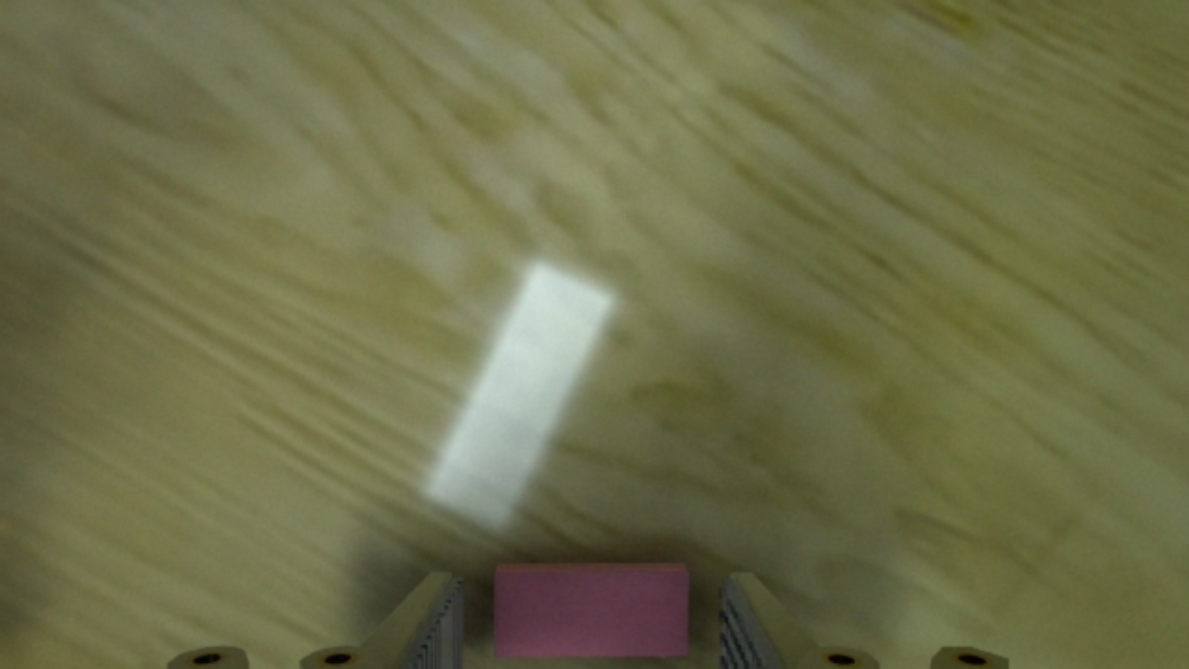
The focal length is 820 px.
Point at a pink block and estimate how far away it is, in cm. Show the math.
Location: (625, 627)
Endpoints: (494, 610), (686, 610)
Size in the image = 686 − 494 = 192 px
Physical size ≈ 4.5 cm
Distance from the camera = focal length × physical size / size in the image = 820 × 4.5 / 192 = 19.2 cm
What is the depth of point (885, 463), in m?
0.201
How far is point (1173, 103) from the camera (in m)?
0.201
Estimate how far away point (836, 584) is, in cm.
20.1
